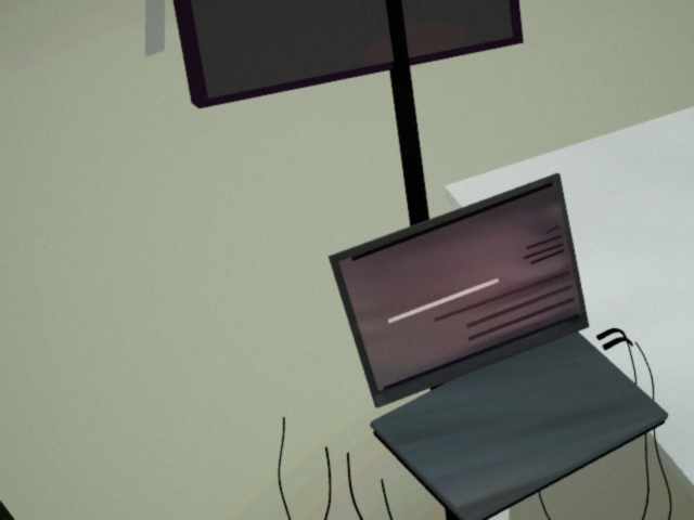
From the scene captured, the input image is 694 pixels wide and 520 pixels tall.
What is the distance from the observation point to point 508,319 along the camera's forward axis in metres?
3.939

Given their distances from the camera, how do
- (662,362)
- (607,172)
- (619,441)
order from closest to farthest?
(619,441), (662,362), (607,172)

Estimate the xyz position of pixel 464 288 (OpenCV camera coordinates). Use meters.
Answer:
(0.164, 0.040, 3.897)

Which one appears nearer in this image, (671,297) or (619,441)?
(619,441)

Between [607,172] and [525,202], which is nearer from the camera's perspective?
[525,202]

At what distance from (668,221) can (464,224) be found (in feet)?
2.453

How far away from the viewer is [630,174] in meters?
4.653

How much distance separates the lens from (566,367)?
393.2 centimetres

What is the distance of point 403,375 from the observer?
12.797 feet

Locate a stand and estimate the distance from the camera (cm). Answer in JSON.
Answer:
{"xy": [418, 187], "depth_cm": 385.1}

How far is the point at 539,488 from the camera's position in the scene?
12.325 feet

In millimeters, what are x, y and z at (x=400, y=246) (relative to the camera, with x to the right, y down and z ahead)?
(74, -19, 3838)

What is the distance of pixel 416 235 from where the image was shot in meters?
3.843

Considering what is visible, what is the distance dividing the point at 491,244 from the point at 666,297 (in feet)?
1.802

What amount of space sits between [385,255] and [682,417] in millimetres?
562

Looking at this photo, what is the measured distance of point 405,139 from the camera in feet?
12.492

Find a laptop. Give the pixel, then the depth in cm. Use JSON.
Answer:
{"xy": [428, 319], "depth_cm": 388.9}

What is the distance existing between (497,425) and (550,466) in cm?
11.3

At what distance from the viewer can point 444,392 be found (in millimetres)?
3914
